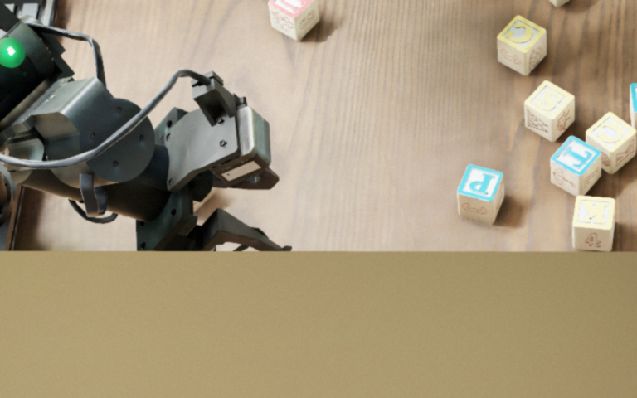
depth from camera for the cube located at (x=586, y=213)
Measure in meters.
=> Roughly 1.89 m.
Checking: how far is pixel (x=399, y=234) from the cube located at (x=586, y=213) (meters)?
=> About 0.15 m.
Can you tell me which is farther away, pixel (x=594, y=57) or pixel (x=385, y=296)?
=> Pixel (x=594, y=57), by depth.
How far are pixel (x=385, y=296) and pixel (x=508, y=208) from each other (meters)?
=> The distance is about 0.93 m.
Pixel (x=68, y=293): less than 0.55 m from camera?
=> Nope.
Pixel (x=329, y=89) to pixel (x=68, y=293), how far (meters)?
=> I'd say 1.01 m.
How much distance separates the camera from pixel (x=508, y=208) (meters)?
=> 1.93 m from the camera.
